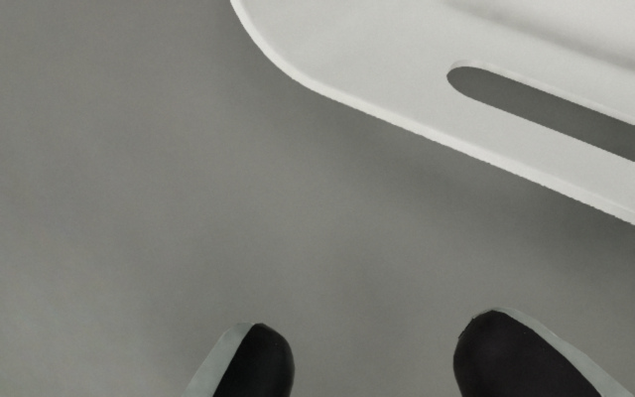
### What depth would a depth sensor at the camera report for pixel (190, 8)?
around 25.4 cm

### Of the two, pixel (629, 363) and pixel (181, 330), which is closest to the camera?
pixel (629, 363)

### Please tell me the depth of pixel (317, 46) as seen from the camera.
around 14.7 cm

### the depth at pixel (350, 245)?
around 27.7 cm

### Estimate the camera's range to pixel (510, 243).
around 23.8 cm

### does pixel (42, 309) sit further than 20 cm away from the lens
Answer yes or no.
yes

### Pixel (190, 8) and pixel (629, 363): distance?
around 26.1 cm

